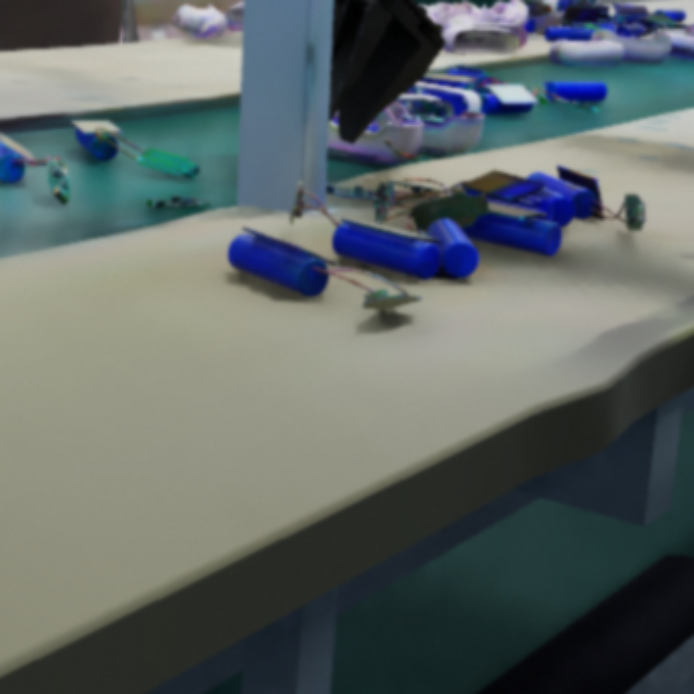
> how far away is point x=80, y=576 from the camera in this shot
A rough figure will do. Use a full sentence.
In camera coordinates, point x=80, y=576 has a depth of 51 centimeters.
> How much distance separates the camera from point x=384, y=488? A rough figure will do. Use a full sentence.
From the viewpoint of this photo, point x=384, y=488 is 61 centimeters away.
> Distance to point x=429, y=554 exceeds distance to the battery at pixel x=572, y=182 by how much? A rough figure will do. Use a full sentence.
The range offset of point x=429, y=554 beyond the battery at pixel x=572, y=182 is 100 centimeters.
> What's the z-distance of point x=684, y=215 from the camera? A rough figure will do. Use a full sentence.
The range from the camera to point x=684, y=215 is 112 centimeters.
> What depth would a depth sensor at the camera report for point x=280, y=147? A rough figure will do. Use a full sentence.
Point x=280, y=147 lies at roughly 103 centimeters from the camera.
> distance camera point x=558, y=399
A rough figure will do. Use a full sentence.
Looking through the camera, point x=558, y=399 is about 72 centimeters away.
